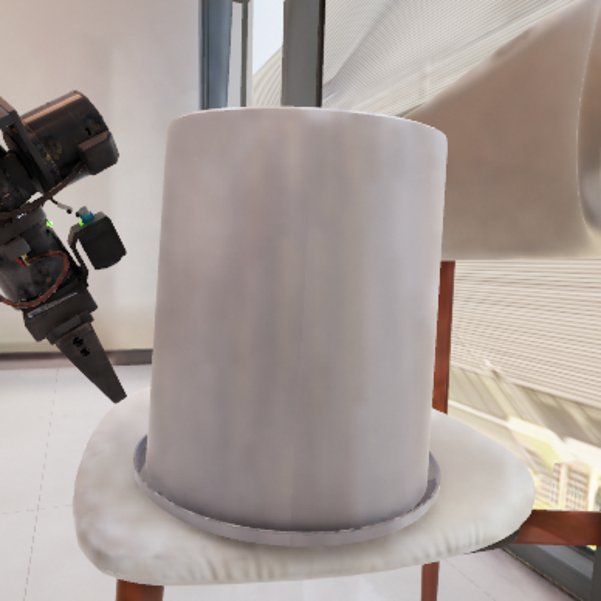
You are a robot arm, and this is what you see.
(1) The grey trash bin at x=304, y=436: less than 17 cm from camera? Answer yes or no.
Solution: no
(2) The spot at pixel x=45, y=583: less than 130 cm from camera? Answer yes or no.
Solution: yes
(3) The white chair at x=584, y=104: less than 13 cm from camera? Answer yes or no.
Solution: no
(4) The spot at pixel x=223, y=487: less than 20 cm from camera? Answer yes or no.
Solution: no
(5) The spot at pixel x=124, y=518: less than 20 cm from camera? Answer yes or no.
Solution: no
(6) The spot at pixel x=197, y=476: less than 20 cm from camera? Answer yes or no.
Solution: no
